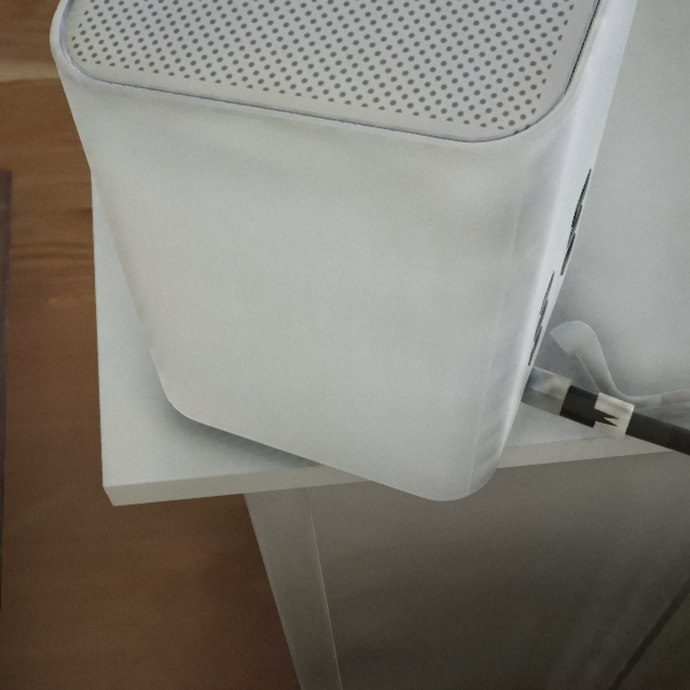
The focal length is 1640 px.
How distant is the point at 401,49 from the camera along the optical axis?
0.29 meters

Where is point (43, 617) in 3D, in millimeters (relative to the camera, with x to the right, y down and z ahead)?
(-201, 182, 1096)

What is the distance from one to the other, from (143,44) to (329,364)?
0.11 meters

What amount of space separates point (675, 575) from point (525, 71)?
433 millimetres

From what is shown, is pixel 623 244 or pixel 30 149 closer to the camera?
pixel 623 244

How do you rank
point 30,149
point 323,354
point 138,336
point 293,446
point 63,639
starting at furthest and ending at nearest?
point 30,149 → point 63,639 → point 138,336 → point 293,446 → point 323,354

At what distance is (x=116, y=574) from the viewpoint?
110.6cm

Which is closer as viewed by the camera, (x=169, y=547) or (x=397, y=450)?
(x=397, y=450)

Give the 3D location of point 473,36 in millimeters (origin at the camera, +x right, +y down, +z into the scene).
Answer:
(22, -54, 286)

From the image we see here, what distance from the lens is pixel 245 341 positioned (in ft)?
1.29

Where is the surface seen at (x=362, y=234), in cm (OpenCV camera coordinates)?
(0.3, -2.1, 31.8)

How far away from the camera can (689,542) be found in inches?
24.80

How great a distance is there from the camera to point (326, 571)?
619 mm

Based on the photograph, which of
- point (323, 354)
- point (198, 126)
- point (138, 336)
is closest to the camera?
point (198, 126)

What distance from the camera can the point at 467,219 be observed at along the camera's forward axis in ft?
0.97

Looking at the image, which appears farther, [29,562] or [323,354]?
[29,562]

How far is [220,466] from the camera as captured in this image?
0.48 m

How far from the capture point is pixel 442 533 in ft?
1.92

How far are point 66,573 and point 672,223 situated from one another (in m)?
0.69

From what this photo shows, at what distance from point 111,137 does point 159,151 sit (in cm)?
1.0

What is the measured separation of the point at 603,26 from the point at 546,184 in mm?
31

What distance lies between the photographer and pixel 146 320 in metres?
0.41

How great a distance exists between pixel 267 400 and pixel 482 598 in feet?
0.92
